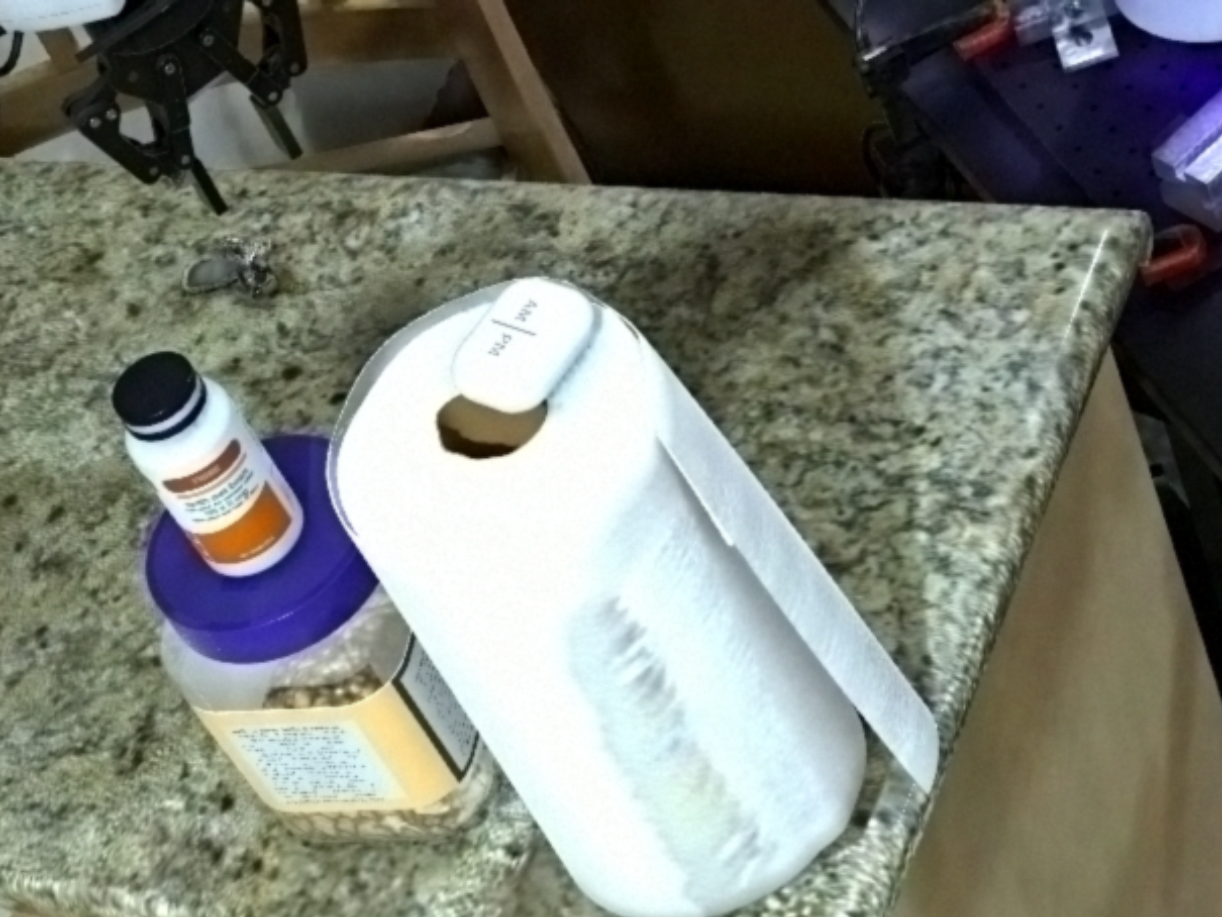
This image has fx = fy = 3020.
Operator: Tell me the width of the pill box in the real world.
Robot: 0.06 metres
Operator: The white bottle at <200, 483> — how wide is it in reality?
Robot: 0.05 metres
